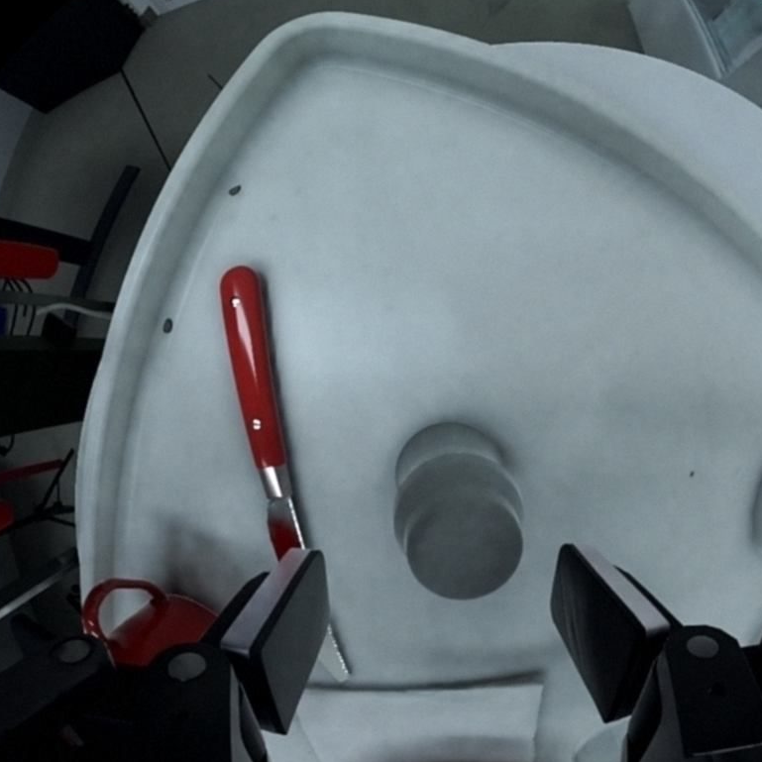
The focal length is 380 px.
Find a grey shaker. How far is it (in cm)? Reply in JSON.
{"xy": [458, 515], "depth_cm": 8.1}
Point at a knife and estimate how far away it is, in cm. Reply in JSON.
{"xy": [249, 324], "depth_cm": 13.5}
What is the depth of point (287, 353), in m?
0.147
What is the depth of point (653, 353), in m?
0.144
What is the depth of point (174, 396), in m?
0.151
